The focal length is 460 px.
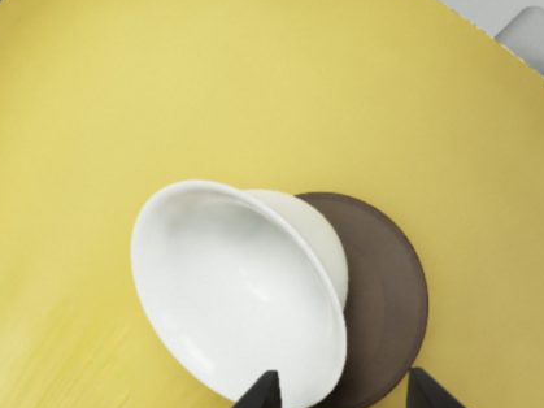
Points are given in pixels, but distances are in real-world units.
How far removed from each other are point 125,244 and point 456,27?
20.3 cm

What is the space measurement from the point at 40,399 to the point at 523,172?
29.8 centimetres

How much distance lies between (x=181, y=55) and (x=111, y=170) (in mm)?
78

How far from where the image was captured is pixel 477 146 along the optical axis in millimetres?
184

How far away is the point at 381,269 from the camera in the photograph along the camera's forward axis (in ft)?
0.604

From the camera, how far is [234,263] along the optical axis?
19.3 cm

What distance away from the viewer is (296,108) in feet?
0.731

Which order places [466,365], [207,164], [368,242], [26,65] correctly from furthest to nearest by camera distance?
1. [26,65]
2. [207,164]
3. [368,242]
4. [466,365]

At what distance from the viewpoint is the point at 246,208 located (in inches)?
7.08

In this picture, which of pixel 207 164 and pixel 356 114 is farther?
pixel 207 164

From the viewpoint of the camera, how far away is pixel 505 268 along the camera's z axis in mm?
168

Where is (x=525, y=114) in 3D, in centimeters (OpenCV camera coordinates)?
(10.8, -4.2, 17.9)

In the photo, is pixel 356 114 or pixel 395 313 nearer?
pixel 395 313

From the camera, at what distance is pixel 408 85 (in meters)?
0.203

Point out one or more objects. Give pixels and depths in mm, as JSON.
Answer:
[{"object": "white teacup", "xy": [196, 260], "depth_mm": 183}]

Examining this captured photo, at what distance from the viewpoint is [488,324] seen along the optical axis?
0.165m

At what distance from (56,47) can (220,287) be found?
9.96 inches

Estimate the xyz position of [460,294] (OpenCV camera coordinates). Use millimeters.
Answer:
(75, 36, 173)
